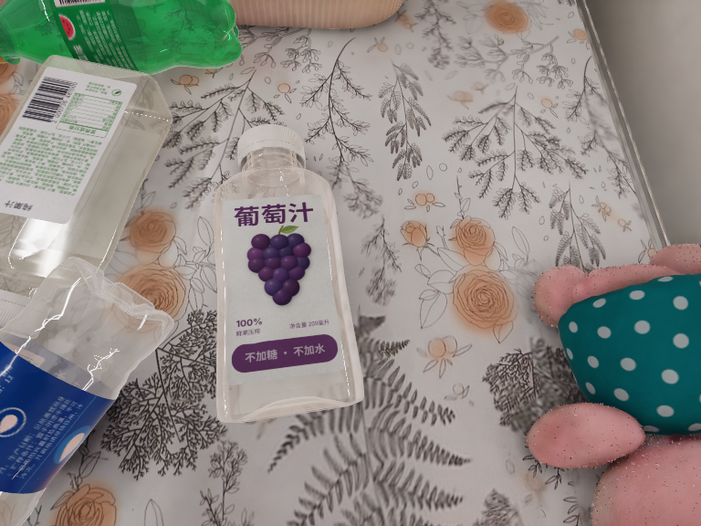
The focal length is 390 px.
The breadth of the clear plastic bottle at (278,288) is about 6.1 centimetres.
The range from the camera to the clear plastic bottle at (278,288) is 18.9 centimetres.
